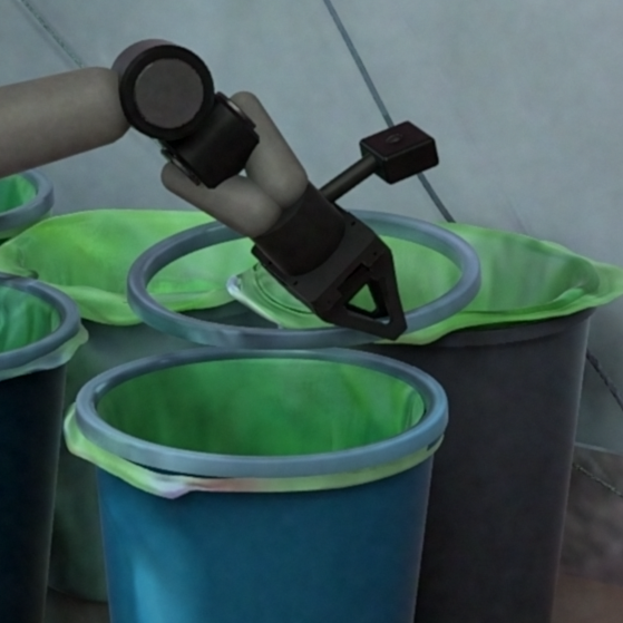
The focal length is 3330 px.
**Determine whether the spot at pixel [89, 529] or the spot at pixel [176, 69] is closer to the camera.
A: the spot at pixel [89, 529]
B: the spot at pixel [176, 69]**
B: the spot at pixel [176, 69]

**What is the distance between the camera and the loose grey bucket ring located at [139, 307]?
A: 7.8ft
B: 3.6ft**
A: 7.8ft

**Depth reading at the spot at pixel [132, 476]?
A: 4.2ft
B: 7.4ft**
B: 7.4ft

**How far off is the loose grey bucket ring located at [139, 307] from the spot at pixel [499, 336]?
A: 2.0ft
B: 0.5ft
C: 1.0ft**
C: 1.0ft

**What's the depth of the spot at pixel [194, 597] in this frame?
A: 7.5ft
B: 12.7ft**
A: 7.5ft

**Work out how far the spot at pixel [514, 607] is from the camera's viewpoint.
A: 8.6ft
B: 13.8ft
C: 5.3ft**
A: 8.6ft

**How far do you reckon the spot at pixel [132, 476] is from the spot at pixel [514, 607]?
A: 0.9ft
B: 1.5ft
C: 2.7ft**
B: 1.5ft

